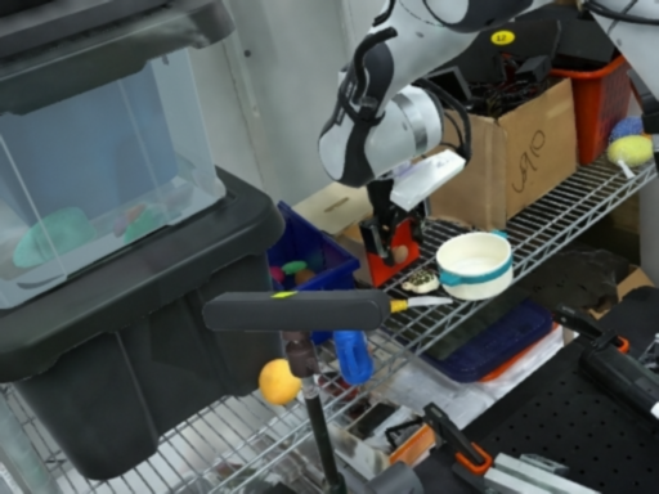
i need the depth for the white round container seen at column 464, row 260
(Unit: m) roughly 1.28 m
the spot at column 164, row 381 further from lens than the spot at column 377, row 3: no
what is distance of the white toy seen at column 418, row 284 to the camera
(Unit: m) roughly 1.23 m
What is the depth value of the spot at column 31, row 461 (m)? roughly 0.79 m
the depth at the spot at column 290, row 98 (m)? roughly 2.15 m
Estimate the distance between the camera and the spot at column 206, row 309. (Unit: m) roughly 0.66 m
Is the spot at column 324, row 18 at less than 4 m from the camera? yes
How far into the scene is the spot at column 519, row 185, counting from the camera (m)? roughly 1.36 m
